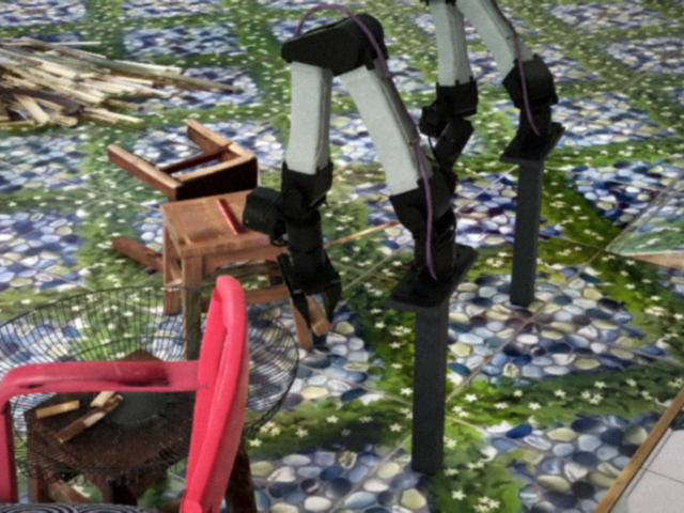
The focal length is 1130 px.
**Question:** How far is the split firewood stick @ (x=97, y=414) from me, looking through this camera? A rough figure will do.
**Answer:** ~1.6 m

**Question:** Say whether the black wire basket @ (x=134, y=401) sits closer to the lens than the red chair @ (x=216, y=425) does. Write 1 for yes and 0 for no.
**Answer:** 0

**Question:** What's the depth of pixel (x=547, y=507) in this frame? A rough figure will do.
**Answer:** ~1.8 m

**Question:** In terms of distance to the camera, which is greater: pixel (x=343, y=311) or pixel (x=127, y=120)?
**Answer:** pixel (x=127, y=120)

**Question:** How far does pixel (x=74, y=148) lie from the point of view of this shot? A rough figure will do.
**Answer:** ~3.2 m

**Question:** Estimate the camera's range to pixel (x=532, y=227). A rough figure will do.
**Answer:** ~2.3 m

**Question:** The split firewood stick @ (x=97, y=414) to the red chair @ (x=216, y=425), how far? A rough figure will do.
**Answer:** ~0.7 m

